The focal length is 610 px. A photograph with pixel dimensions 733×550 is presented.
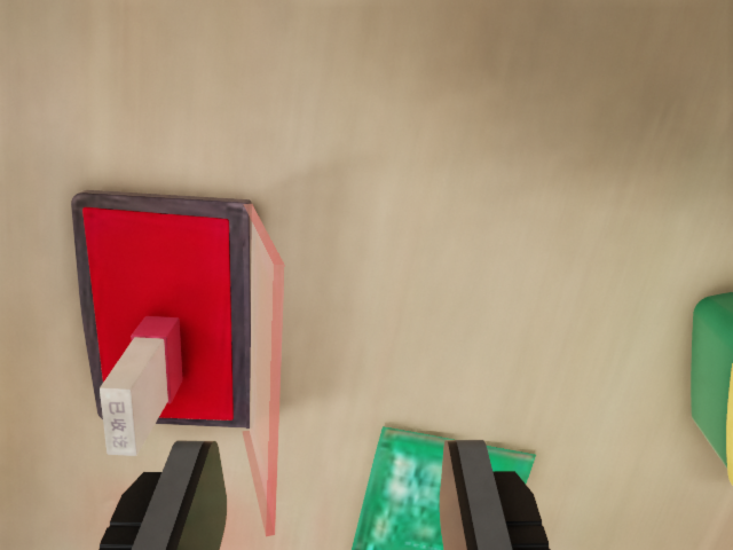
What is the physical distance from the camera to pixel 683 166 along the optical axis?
11.43 inches

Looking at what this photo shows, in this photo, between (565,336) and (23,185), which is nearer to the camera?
(23,185)

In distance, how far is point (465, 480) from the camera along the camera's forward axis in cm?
10.0

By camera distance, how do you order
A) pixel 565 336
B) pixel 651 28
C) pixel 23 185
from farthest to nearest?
1. pixel 565 336
2. pixel 23 185
3. pixel 651 28

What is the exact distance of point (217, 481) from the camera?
0.112m

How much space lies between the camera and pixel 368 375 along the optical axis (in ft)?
1.090

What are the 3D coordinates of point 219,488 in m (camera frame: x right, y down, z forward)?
(-0.027, 0.039, 0.113)

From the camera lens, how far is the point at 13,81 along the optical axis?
275 mm

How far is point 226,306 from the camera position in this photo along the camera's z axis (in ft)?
1.009

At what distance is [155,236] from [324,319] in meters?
0.093

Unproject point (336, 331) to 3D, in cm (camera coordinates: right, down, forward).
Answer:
(-1.6, 3.0, 32.2)

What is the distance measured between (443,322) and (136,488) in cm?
23.1

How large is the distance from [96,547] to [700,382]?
36.1 centimetres

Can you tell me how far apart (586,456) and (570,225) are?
14.1 centimetres

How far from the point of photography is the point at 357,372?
1.088ft

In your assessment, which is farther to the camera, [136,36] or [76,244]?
[76,244]

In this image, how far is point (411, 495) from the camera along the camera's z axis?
354mm

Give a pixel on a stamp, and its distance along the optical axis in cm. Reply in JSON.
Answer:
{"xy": [124, 399], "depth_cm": 25.3}
